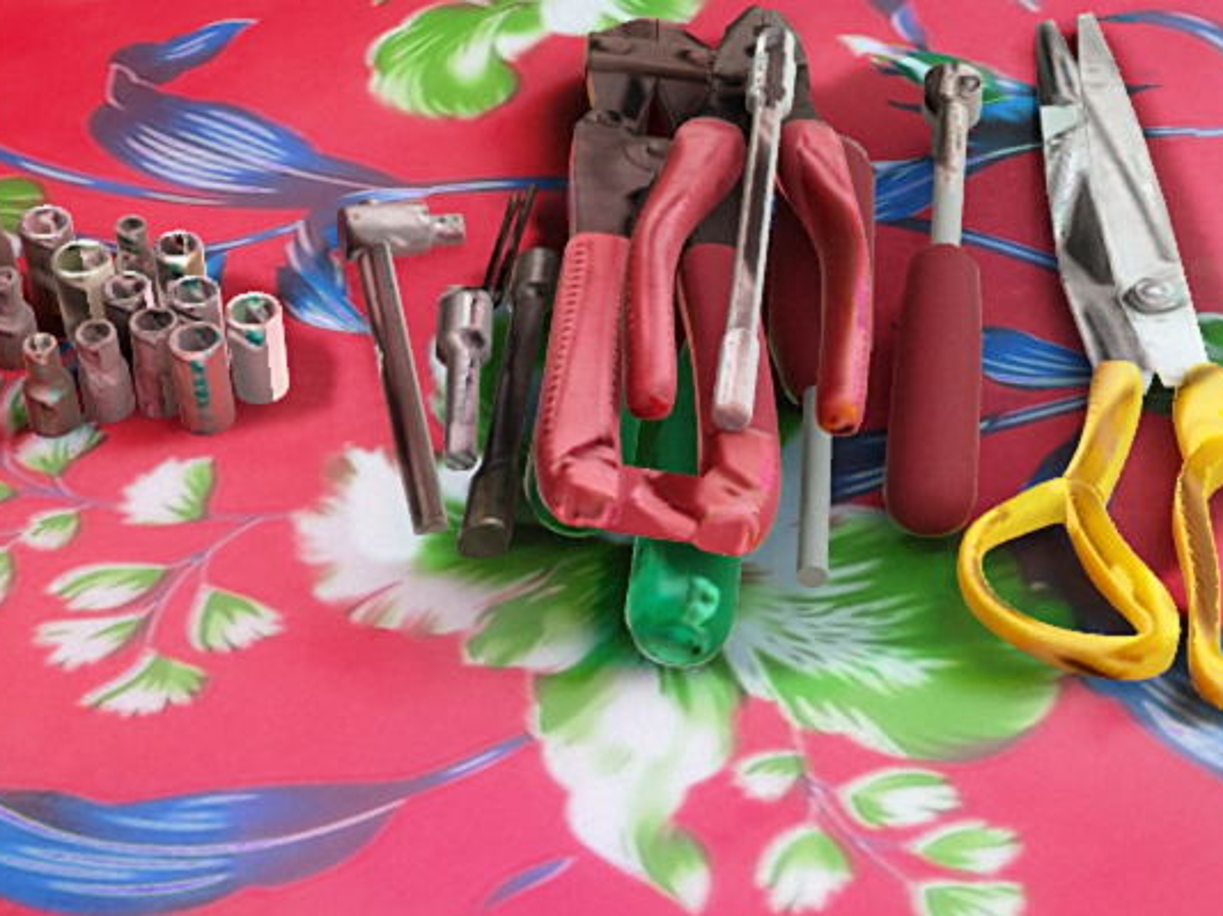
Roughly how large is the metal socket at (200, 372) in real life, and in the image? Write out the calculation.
Actual span ≈ 2.7 cm
Endpoints: (192, 321), (211, 436)
Span in the image = √((211 - 192)² + (436 - 321)²) = 117 px
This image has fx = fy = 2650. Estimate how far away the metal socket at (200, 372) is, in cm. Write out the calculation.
Distance from the camera = focal length · actual span / span in the image = 2650 · 2.7 / 117 = 61.2 cm
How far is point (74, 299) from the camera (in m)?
0.616
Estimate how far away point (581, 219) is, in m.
0.610
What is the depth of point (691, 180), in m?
0.604
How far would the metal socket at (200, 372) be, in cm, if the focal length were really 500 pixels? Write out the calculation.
Distance from the camera = focal length · actual span / span in the image = 500 · 2.7 / 117 = 11.5 cm
